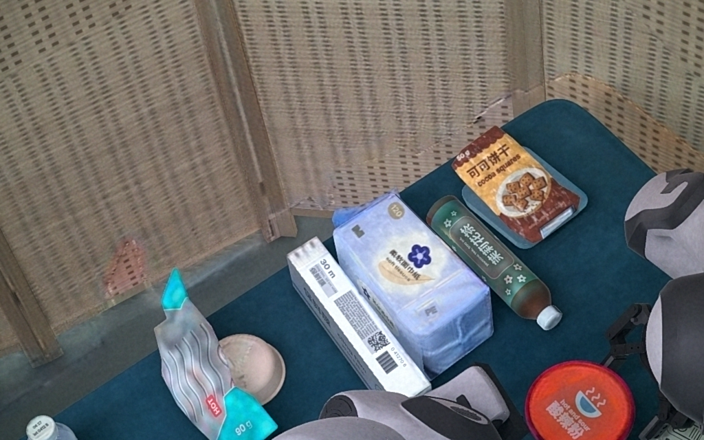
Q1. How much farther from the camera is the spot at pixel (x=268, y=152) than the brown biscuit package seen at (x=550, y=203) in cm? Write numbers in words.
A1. Seventy-seven centimetres.

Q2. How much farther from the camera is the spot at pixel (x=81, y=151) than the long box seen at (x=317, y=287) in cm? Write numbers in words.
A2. Sixty-one centimetres.

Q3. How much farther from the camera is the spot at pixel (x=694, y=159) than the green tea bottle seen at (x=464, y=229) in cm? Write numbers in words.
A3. Forty-two centimetres.

